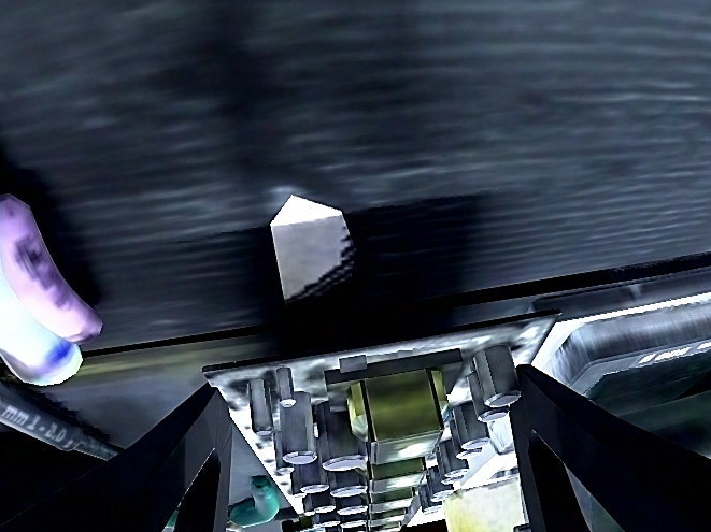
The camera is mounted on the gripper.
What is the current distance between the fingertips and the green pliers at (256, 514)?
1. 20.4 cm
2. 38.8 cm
1. 20.4 cm
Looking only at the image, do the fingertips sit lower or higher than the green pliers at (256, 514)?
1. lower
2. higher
2. higher
